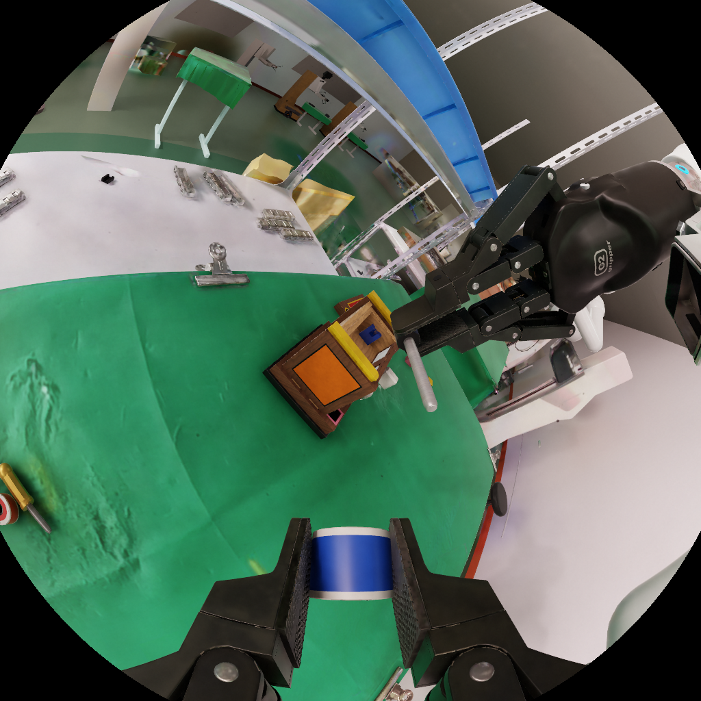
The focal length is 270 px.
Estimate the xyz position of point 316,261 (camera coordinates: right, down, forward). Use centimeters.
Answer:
(-9.1, -24.0, 70.0)

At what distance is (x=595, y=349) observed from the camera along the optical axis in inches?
36.55

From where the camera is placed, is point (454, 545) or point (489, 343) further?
point (489, 343)

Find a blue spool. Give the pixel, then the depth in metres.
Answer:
(353,557), 0.051 metres

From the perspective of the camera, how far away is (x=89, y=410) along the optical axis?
0.455ft

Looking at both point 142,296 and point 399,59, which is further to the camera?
point 142,296

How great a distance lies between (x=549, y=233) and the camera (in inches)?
4.10

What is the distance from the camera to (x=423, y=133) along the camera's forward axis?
219mm

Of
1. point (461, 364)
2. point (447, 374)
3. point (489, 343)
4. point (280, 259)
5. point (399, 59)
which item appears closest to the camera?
point (399, 59)

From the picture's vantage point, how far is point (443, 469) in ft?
1.472

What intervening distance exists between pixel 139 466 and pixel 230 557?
105mm

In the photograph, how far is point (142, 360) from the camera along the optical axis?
191 mm

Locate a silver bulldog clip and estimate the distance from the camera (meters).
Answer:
(215, 279), 0.286 meters

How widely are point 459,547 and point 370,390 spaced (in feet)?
1.259

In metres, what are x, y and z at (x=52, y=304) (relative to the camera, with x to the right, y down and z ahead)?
(-0.266, -0.041, 0.134)

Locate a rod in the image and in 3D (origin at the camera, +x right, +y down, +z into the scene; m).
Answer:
(404, 344), at (0.029, -0.003, 0.145)

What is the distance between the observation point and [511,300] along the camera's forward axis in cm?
13.9

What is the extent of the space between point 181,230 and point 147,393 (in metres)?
0.385

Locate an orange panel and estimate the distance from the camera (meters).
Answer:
(314, 372), 0.259 meters

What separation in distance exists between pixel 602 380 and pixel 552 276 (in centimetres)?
177.2

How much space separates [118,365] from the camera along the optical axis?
0.564 feet
